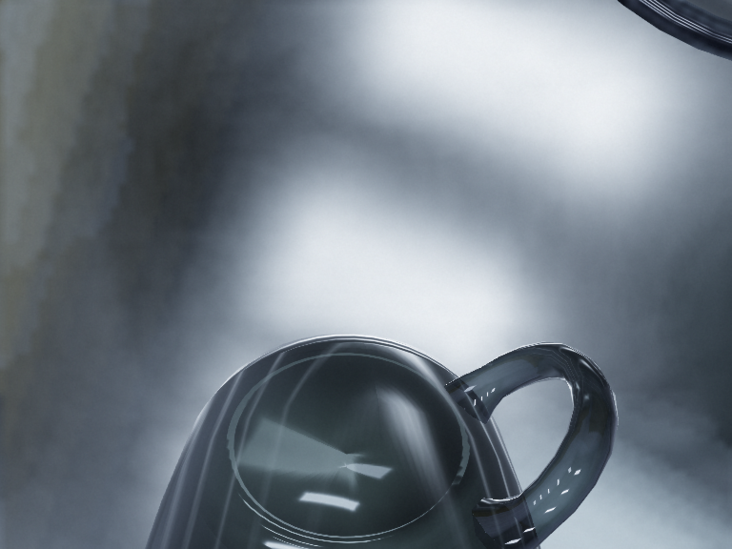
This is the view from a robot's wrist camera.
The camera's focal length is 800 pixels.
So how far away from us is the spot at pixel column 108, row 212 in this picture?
Around 0.111 m
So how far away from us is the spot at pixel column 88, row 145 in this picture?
Around 0.106 m
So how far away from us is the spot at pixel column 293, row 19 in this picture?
Around 0.099 m
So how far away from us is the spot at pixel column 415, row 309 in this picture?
Around 0.118 m
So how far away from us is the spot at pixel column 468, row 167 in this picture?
Around 0.108 m
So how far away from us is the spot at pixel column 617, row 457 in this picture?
Around 0.131 m
